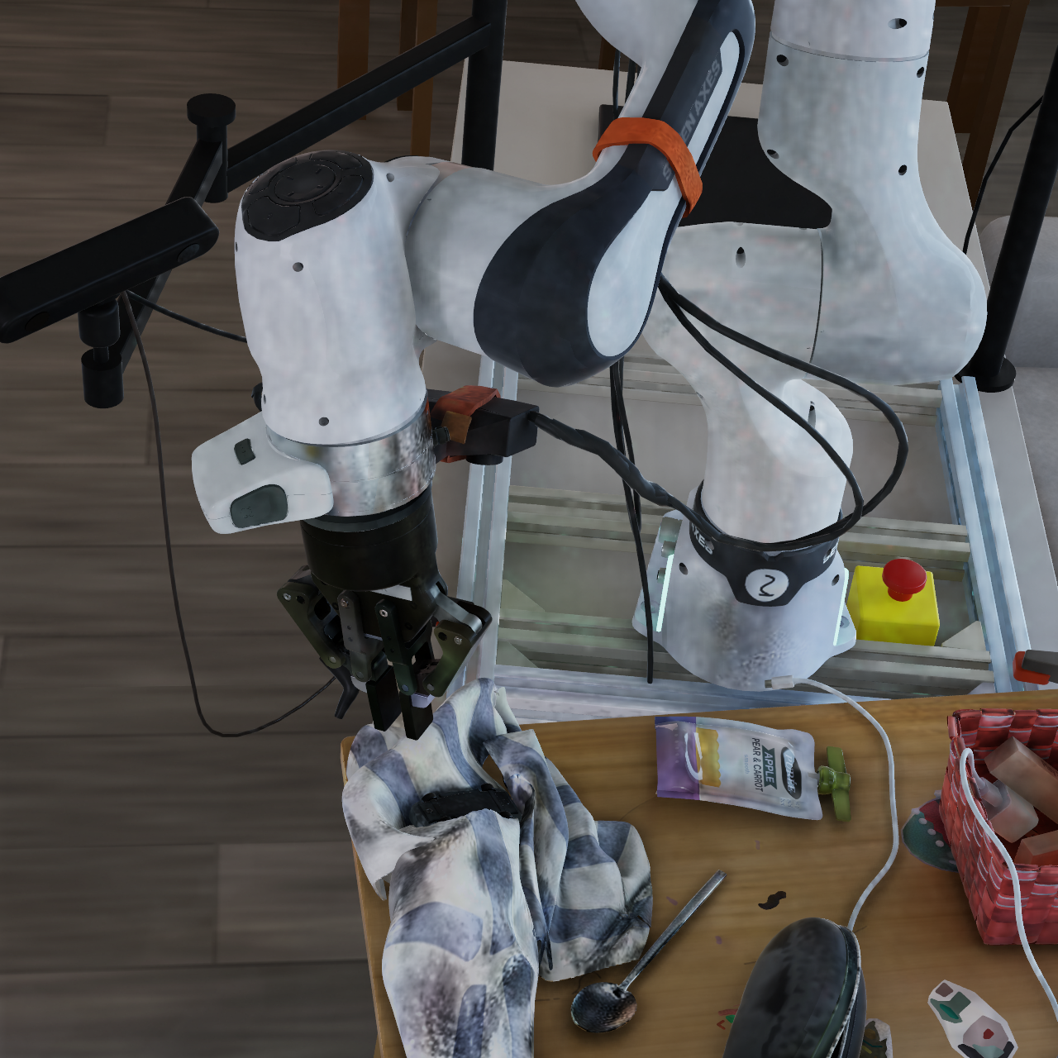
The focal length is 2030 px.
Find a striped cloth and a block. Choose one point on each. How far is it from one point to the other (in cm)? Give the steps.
Striped cloth: pixel (474, 869), depth ≈ 118.7 cm
Block: pixel (1030, 774), depth ≈ 130.2 cm
Gap in the image plane ≈ 35.6 cm
Depth gap = 130.2 - 118.7 = 11.5 cm
Straight-line distance = sqrt(gap in the image plane^2 + depth gap^2) = sqrt(35.6^2 + 11.5^2) = 37.4 cm
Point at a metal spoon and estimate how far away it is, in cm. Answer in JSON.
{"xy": [604, 998], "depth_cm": 120.2}
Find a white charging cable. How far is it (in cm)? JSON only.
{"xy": [789, 679], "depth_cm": 141.5}
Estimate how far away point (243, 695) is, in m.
2.653
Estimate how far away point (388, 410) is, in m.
1.056
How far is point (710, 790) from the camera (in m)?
1.303
